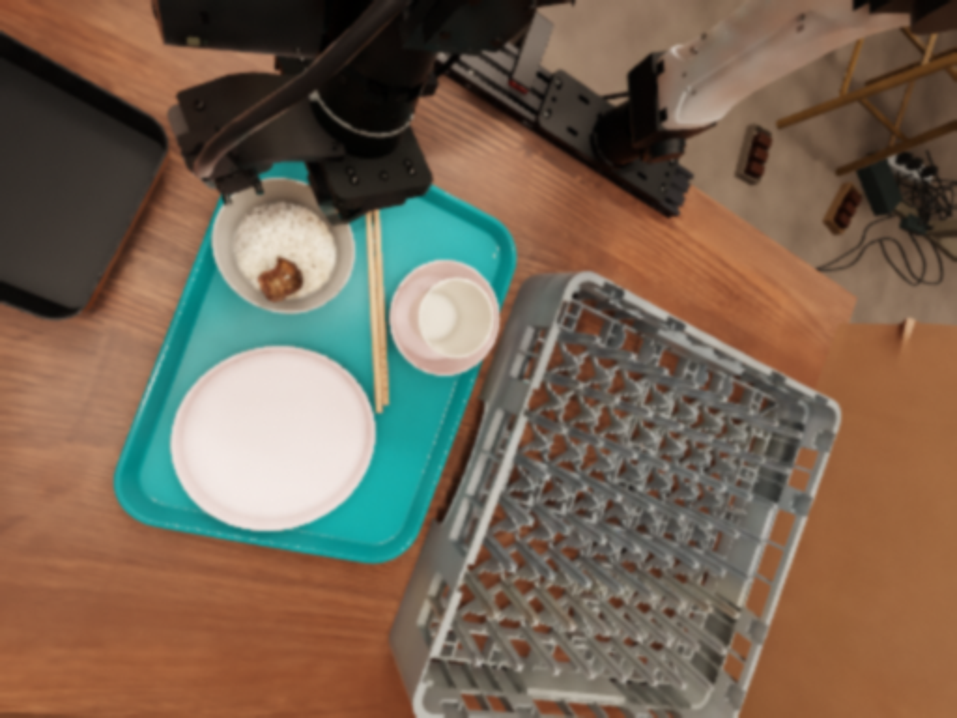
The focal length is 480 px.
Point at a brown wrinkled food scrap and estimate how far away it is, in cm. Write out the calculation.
Position in the image: (273, 281)
Endpoints: (265, 297), (297, 265)
Size in pixels = √((297 − 265)² + (297 − 265)²) = 45 px
Actual size ≈ 4.3 cm
Depth = focal length × actual size ÷ size in pixels = 480 × 4.3 ÷ 45 = 45.9 cm
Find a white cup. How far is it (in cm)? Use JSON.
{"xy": [457, 303], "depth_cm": 52.9}
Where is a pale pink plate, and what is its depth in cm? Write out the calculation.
Position in the image: (307, 434)
Endpoints: (273, 346), (273, 530)
Size in pixels = 530 − 346 = 184 px
Actual size ≈ 18.6 cm
Depth = focal length × actual size ÷ size in pixels = 480 × 18.6 ÷ 184 = 48.5 cm
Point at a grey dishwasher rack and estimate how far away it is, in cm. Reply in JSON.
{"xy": [694, 653], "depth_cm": 74.8}
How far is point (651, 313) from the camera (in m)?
0.534
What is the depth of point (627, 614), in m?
0.673
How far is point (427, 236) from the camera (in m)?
0.528
